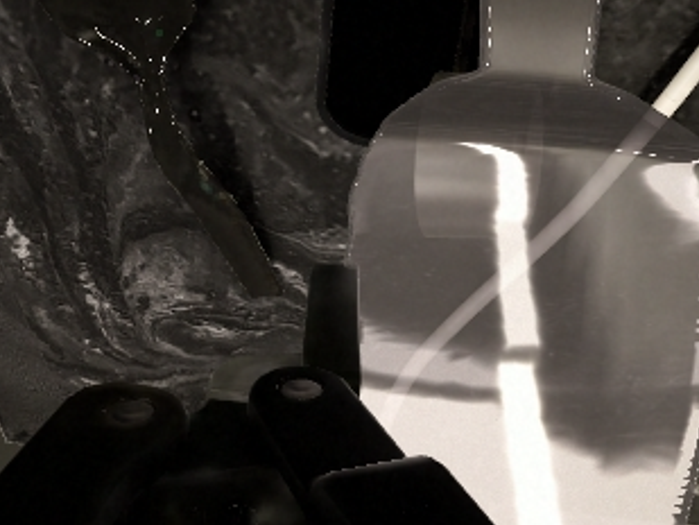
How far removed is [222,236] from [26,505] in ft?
1.27

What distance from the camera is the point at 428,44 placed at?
0.32 meters

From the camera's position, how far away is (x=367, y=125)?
293mm

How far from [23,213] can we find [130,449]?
420mm

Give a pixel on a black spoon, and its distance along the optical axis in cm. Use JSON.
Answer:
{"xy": [143, 10], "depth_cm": 40.2}

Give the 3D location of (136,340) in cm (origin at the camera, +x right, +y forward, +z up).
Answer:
(-11.5, 56.2, -4.2)

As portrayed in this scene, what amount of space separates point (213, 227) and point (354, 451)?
0.38 m

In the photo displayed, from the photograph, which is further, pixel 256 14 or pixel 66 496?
pixel 256 14

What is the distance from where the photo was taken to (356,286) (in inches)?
5.91

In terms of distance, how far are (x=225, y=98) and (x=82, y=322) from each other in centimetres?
18.4

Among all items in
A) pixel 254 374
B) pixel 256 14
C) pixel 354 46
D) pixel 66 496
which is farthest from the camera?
pixel 256 14

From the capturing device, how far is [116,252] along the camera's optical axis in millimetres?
511

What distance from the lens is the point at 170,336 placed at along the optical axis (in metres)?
0.56

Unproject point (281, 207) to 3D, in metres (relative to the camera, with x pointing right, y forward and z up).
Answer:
(-0.031, 0.473, 0.025)

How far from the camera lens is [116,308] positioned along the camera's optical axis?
0.54 metres

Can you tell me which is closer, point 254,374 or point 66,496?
point 66,496

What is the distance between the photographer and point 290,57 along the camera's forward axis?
412 mm

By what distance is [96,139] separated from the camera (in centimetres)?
45.8
